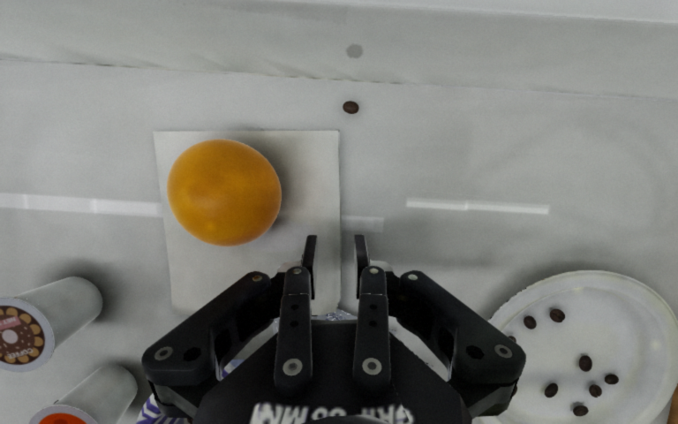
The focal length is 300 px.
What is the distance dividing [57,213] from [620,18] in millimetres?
320

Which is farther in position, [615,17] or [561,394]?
[561,394]

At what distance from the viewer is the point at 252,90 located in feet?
0.645

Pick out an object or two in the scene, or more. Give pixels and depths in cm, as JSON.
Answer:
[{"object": "coffee pod", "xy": [22, 319], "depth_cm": 17.8}, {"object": "orange fruit", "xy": [239, 180], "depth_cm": 15.5}]

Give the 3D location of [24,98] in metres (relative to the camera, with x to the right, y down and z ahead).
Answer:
(-0.209, -0.075, 0.200)

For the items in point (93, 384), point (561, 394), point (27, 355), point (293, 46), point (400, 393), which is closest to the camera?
point (400, 393)

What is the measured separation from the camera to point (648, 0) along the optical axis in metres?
0.094

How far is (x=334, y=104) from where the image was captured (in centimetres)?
19.8

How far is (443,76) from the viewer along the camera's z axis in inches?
6.76

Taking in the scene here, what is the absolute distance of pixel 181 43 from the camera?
14.4 cm

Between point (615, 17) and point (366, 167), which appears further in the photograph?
point (366, 167)

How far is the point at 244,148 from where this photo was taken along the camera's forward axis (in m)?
0.168

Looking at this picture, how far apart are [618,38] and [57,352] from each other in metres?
0.387

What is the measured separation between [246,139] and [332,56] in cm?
8.3

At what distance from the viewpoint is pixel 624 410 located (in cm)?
22.8

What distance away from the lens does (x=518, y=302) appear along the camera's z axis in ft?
0.671

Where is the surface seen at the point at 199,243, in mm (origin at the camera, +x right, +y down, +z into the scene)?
(-99, 22, 215)

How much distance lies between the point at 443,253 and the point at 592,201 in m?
0.107
